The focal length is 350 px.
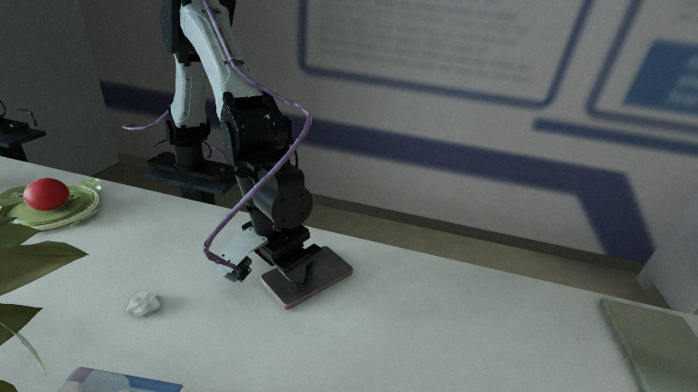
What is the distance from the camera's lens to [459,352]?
0.51 metres

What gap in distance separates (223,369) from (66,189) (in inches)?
20.53

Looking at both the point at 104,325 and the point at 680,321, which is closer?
the point at 104,325

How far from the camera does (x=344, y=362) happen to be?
1.585 ft

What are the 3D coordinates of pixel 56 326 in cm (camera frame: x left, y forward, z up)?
(40.4, 48.9, -18.0)

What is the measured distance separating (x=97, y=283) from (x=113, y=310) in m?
0.07

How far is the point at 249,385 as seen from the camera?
1.457ft

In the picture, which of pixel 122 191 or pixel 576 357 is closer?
pixel 576 357

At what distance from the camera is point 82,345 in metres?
0.47

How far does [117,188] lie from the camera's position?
79.9cm

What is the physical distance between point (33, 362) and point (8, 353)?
3.9 cm

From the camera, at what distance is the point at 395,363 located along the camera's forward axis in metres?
0.49

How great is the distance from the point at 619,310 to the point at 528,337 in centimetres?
18.8

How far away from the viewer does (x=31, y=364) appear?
1.445 ft

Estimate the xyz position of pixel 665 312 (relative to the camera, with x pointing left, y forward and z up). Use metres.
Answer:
(-0.560, 0.625, -0.207)

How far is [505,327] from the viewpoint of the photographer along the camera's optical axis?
1.846 ft

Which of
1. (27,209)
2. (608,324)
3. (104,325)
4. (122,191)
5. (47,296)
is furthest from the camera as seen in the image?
(122,191)
